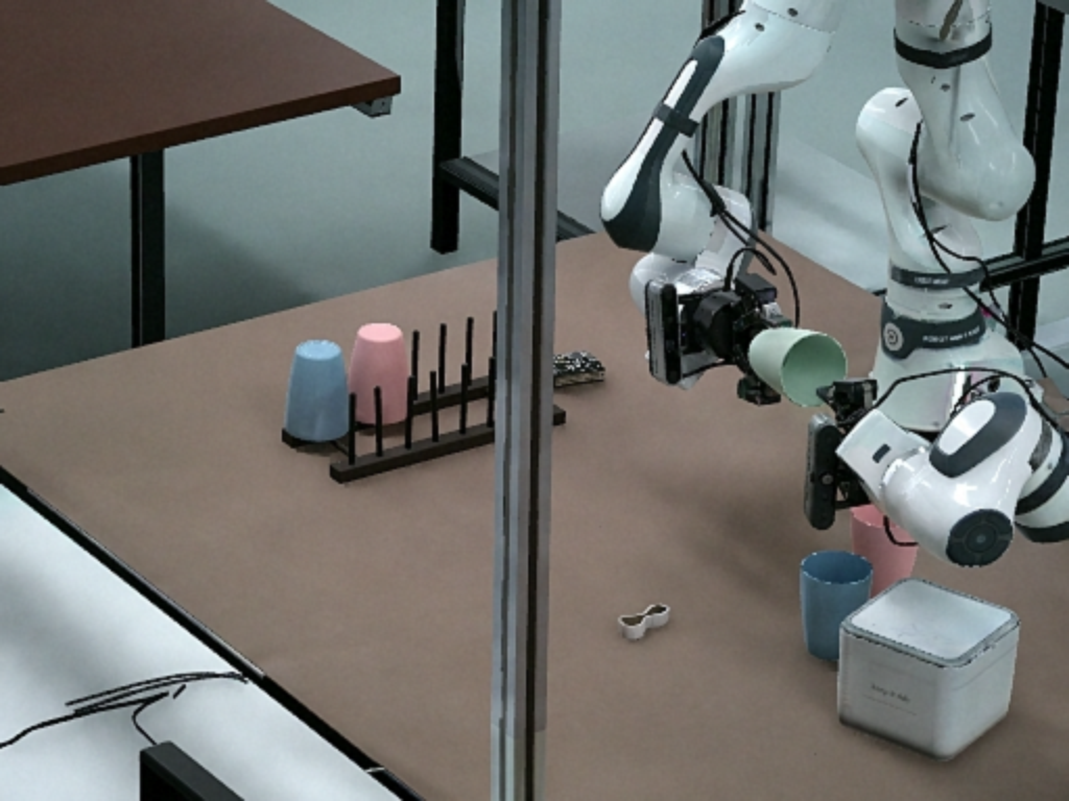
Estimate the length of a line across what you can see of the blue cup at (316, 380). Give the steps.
True size: about 12.1 cm
Endpoints: (316, 340), (316, 441)
Apparent size = 441 - 340 = 101 px
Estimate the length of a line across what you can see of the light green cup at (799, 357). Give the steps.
True size: about 8.2 cm
Endpoints: (773, 389), (820, 334)
Apparent size = sqrt((820 - 773)^2 + (389 - 334)^2) = 72 px
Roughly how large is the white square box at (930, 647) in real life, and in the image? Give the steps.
True size: about 18.5 cm
Endpoints: (896, 746), (951, 589)
Apparent size = sqrt((951 - 896)^2 + (746 - 589)^2) = 166 px
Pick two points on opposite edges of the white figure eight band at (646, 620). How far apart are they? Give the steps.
True size: about 6.1 cm
Endpoints: (618, 631), (667, 613)
Apparent size = sqrt((667 - 618)^2 + (631 - 613)^2) = 52 px
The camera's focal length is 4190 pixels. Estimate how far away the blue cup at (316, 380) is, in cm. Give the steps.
Depth = focal length * true size / apparent size = 4190 * 12.1 / 101 = 502.0 cm
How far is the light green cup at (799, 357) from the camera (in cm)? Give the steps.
Depth = focal length * true size / apparent size = 4190 * 8.2 / 72 = 477.2 cm
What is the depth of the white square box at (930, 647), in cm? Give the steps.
Depth = focal length * true size / apparent size = 4190 * 18.5 / 166 = 467.0 cm
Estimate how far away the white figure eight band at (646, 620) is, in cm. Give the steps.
Depth = focal length * true size / apparent size = 4190 * 6.1 / 52 = 491.5 cm
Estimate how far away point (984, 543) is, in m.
4.184
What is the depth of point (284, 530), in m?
4.812
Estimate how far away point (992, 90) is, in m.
4.873
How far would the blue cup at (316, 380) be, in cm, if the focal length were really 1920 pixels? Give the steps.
Depth = focal length * true size / apparent size = 1920 * 12.1 / 101 = 230.0 cm
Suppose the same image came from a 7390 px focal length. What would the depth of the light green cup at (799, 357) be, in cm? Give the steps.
Depth = focal length * true size / apparent size = 7390 * 8.2 / 72 = 841.6 cm
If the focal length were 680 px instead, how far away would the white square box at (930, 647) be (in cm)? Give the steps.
Depth = focal length * true size / apparent size = 680 * 18.5 / 166 = 75.8 cm
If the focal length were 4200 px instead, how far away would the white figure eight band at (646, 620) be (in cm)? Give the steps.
Depth = focal length * true size / apparent size = 4200 * 6.1 / 52 = 492.7 cm
